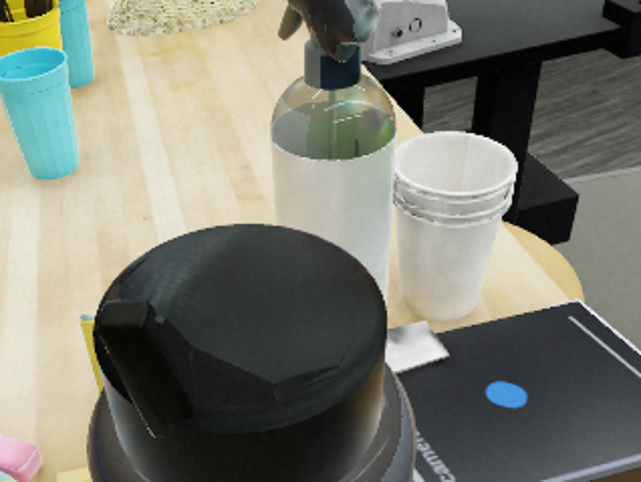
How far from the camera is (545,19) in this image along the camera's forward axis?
126.9 centimetres

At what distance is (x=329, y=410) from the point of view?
0.148 m

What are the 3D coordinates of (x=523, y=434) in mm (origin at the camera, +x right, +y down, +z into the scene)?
(104, 102, 415)

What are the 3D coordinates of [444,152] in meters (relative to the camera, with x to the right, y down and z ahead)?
(0.085, -0.063, 0.545)

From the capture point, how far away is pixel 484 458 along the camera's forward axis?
400 millimetres

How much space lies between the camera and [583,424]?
42.4 centimetres

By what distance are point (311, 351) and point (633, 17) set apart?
1206mm

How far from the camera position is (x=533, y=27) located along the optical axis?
1.246 m

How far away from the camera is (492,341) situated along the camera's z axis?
47.2 cm

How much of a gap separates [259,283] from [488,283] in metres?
0.445

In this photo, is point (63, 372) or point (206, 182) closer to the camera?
point (63, 372)

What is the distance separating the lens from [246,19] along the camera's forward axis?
1049 mm

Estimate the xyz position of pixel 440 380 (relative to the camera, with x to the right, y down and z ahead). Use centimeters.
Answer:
(6.6, 8.0, 44.3)

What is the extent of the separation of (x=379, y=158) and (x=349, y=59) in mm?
57

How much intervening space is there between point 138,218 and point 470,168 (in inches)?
11.69

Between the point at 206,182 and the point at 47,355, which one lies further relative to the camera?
the point at 206,182

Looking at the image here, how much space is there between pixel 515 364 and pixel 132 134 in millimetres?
497

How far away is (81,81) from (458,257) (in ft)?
1.874

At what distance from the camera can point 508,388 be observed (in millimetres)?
442

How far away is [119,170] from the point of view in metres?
0.731
